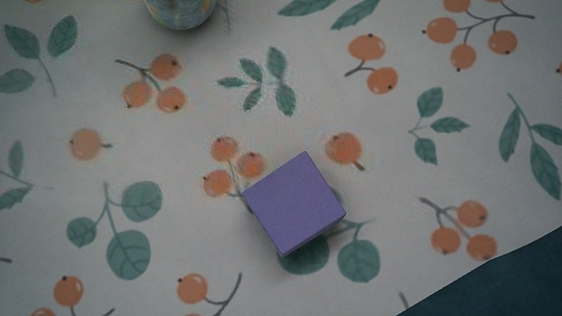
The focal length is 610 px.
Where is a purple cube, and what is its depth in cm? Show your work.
Location: (290, 188)
Opposite edges: (261, 225), (326, 183)
Span in pixels = √((326 − 261)² + (225 − 183)²) = 77 px
True span ≈ 5.2 cm
Depth = focal length × true span ÷ span in pixels = 610 × 5.2 ÷ 77 = 41.2 cm
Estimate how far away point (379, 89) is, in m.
0.474
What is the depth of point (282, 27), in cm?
48.6
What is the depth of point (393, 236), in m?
0.451
